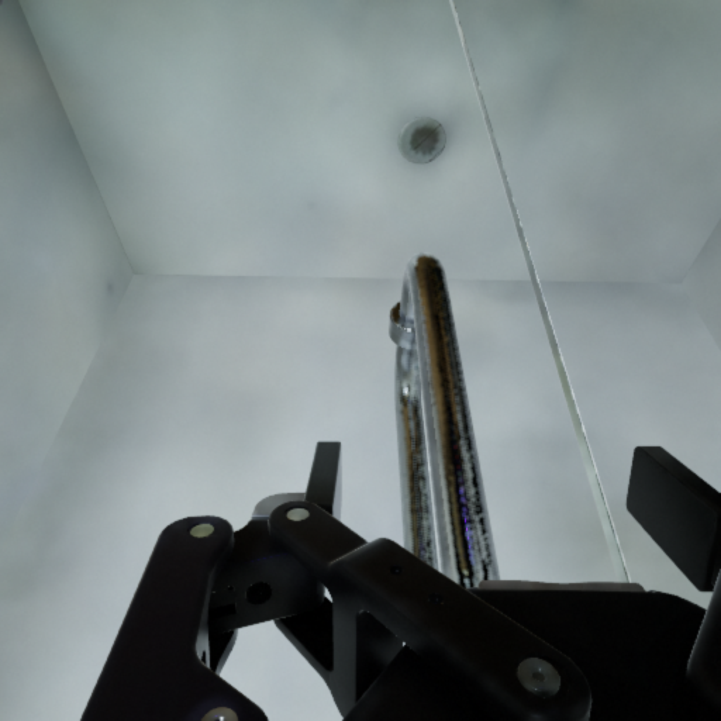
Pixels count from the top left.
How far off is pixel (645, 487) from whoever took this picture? 145 mm
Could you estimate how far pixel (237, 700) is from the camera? 66 mm
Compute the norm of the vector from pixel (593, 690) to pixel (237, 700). 48 mm
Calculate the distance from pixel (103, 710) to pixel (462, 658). 46 mm
